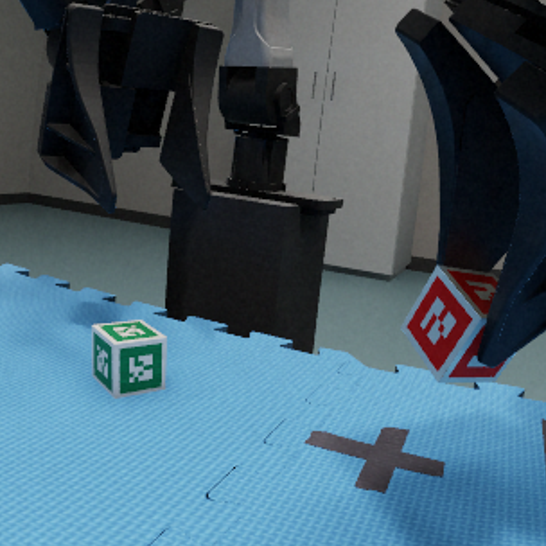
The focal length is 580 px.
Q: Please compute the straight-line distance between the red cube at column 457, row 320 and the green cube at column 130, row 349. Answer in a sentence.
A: distance from the red cube at column 457, row 320 to the green cube at column 130, row 349 is roughly 7.1 inches
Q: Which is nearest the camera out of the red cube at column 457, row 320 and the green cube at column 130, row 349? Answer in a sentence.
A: From the camera's viewpoint, the closer of the red cube at column 457, row 320 and the green cube at column 130, row 349 is the red cube.
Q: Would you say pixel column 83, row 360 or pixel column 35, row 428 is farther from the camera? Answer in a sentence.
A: Of the pair pixel column 83, row 360 and pixel column 35, row 428, the one farther out is pixel column 83, row 360.
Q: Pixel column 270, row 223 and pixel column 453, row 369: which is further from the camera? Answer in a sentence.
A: Checking pixel column 270, row 223 against pixel column 453, row 369, the farther from the camera turns out to be pixel column 270, row 223.
